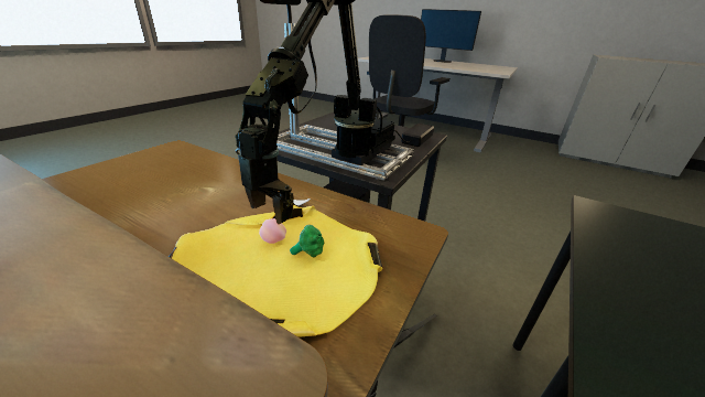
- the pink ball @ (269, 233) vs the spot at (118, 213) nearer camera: the pink ball @ (269, 233)
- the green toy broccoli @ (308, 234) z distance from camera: 45.6 cm
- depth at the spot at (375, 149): 76.3 cm
